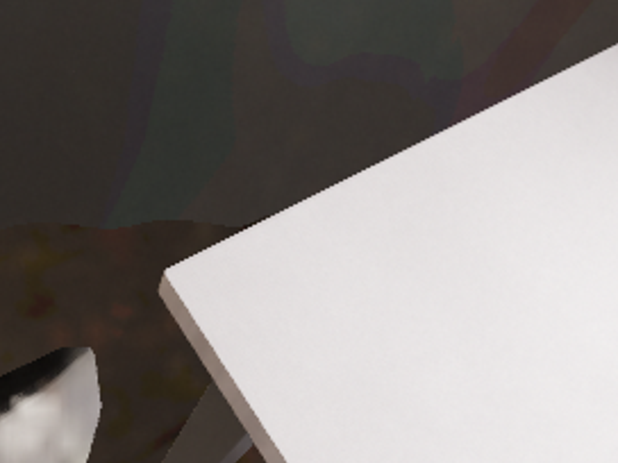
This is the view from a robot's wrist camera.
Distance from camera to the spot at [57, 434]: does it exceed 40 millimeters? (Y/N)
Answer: Y.
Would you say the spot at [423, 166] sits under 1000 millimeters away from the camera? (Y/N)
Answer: Y.
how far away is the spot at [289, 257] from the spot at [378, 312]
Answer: 56 millimeters.
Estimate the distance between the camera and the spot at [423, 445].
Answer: 381 millimeters.
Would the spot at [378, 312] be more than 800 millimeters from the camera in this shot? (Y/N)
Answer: N.
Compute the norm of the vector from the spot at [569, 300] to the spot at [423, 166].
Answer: 119 millimeters.
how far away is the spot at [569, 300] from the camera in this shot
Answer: 449 millimeters.
